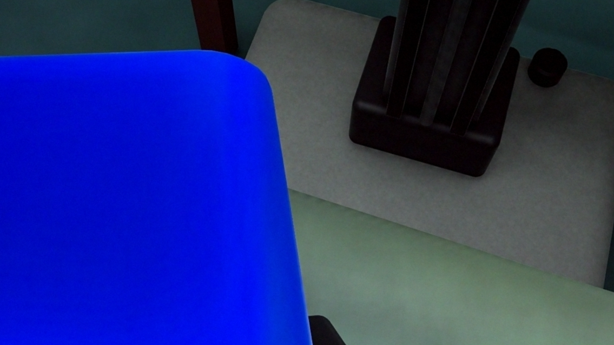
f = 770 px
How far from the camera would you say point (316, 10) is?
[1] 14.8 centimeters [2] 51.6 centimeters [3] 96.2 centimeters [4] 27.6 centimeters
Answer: 3
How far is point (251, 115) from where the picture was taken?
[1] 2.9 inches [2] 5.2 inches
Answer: 1
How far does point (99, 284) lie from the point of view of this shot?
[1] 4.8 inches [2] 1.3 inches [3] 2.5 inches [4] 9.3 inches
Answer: 3
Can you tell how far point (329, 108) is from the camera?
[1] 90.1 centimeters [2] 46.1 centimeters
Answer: 1
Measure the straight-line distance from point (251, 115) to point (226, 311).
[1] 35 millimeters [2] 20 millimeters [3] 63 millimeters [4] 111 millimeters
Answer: 2
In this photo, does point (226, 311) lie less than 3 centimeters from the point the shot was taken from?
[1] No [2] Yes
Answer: 1
